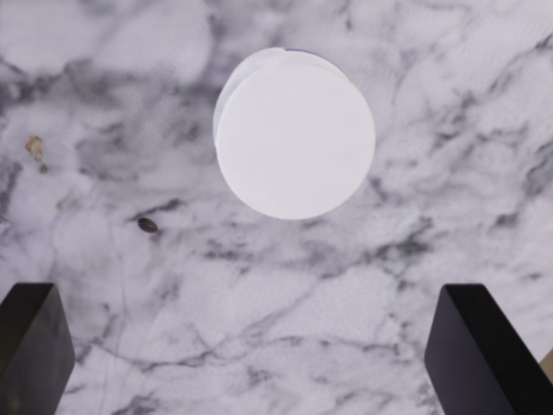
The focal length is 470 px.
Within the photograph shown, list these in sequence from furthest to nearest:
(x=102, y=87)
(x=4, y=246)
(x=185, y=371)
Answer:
(x=185, y=371)
(x=4, y=246)
(x=102, y=87)

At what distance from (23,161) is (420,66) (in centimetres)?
20.1

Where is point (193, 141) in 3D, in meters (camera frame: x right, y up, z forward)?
(-0.041, 0.033, 0.230)

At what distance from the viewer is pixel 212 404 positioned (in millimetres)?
285

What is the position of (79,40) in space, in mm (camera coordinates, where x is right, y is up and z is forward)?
(-91, 77, 212)

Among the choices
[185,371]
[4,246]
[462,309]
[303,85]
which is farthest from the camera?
[185,371]

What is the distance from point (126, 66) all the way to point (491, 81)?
0.174 meters

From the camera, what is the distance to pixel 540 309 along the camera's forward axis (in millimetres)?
275

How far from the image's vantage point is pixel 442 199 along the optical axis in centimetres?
24.9

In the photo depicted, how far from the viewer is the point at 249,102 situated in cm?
13.2

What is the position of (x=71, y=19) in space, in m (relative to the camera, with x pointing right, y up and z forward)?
(-0.094, 0.086, 0.208)

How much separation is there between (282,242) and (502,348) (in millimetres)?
182

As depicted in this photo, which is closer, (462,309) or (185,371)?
(462,309)

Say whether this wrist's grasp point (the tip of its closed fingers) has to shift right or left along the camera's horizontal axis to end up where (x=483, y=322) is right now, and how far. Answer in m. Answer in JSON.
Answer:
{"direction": "right", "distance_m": 0.039}

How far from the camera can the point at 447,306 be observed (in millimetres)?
84

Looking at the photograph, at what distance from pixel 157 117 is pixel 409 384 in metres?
0.214

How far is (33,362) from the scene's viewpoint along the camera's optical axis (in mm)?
74

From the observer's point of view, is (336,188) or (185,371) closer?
(336,188)

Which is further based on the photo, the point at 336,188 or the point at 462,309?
the point at 336,188

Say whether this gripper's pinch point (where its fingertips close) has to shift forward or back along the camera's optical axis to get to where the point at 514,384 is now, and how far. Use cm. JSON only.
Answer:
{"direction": "back", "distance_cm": 3.0}

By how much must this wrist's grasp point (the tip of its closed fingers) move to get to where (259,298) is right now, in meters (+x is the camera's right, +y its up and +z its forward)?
(-0.004, -0.033, 0.165)

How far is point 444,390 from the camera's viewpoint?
0.283 feet

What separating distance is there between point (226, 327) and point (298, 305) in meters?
0.043

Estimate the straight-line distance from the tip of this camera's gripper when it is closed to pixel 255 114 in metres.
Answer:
0.058

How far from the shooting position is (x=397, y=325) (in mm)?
273

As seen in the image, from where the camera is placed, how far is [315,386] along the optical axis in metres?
0.284

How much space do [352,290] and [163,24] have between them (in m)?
0.169
